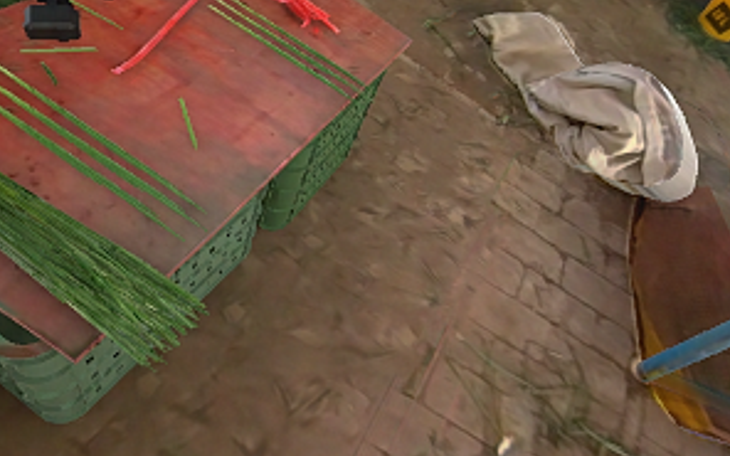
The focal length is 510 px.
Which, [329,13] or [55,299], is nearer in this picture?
[55,299]

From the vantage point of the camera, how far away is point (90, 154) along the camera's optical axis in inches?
31.72

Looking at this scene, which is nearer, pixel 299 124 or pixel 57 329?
pixel 57 329

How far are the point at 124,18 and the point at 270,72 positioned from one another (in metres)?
0.27

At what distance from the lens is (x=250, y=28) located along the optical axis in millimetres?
1026

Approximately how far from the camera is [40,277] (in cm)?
68.6

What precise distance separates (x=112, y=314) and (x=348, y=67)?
0.63 meters

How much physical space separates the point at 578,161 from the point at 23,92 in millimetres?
1488

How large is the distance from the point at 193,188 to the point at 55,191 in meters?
0.17

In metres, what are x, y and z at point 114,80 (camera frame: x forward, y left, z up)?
(0.881, 0.404, 0.256)

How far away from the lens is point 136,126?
85.1cm

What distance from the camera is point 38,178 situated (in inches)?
30.36

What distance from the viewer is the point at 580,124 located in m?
1.65

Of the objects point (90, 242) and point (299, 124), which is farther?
point (299, 124)

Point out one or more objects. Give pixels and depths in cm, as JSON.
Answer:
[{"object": "beige cloth sack", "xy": [578, 107], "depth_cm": 166.8}]

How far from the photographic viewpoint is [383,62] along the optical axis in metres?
1.09

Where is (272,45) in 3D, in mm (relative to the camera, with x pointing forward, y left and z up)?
(1013, 176, 374)

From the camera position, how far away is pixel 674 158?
1.60m
